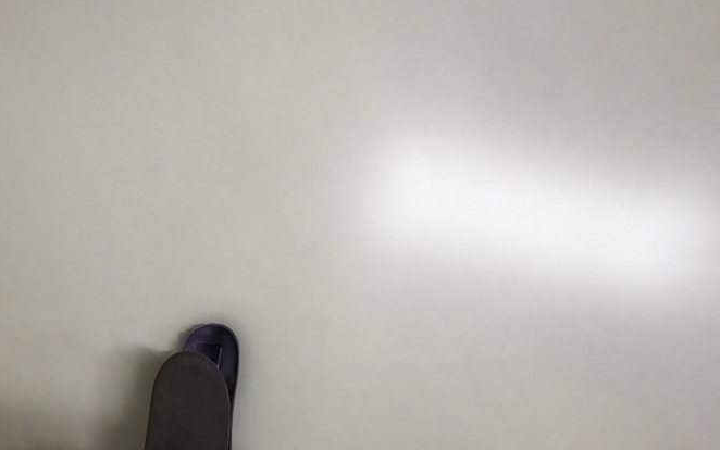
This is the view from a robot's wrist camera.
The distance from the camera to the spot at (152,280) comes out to 9.9 inches.
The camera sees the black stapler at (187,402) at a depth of 7.7 inches.
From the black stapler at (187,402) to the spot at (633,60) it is 13.3 inches.
